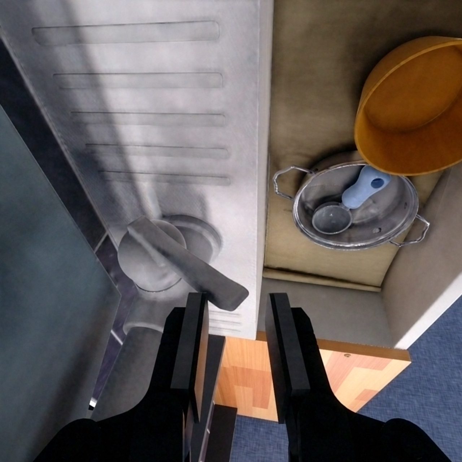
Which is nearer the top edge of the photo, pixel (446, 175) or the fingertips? Pixel (446, 175).
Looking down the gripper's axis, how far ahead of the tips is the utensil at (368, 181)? About 5.6 inches.
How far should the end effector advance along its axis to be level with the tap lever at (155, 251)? About 1.2 inches.
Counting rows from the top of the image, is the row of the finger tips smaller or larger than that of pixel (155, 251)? Larger.
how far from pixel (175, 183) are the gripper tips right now About 3.8 inches.
